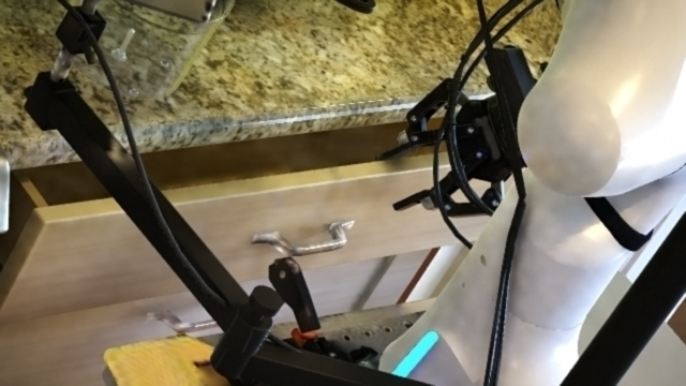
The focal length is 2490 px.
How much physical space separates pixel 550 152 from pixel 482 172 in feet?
1.61

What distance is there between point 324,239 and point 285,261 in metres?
0.27

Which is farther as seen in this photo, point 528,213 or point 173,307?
point 173,307

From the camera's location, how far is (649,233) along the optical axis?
2.01 metres

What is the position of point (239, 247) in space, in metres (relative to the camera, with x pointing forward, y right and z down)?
(2.310, -0.096, 0.050)

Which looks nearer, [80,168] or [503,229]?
[503,229]

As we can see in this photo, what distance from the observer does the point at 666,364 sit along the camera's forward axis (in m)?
2.39

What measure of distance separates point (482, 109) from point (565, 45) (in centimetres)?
46.7

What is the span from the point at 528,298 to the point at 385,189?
0.41m

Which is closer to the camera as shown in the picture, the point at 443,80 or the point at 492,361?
the point at 492,361

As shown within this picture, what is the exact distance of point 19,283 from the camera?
213.2 centimetres

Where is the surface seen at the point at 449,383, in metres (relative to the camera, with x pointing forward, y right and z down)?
(2.053, 0.088, 0.157)

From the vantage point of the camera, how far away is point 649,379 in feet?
7.74

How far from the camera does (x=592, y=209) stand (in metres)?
1.99

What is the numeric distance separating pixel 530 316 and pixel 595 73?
0.814ft

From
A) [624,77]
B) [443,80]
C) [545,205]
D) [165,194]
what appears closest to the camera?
[624,77]

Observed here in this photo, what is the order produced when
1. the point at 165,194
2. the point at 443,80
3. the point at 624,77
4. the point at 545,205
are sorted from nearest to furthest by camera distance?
the point at 624,77 < the point at 545,205 < the point at 165,194 < the point at 443,80

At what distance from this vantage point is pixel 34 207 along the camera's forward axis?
2141 millimetres

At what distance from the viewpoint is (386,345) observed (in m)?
2.18

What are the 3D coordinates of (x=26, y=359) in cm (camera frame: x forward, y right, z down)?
(238.8, -30.4, 16.0)

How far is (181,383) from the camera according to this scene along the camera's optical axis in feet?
6.71

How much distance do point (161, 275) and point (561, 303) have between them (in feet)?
1.39

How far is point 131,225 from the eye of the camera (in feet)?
7.12
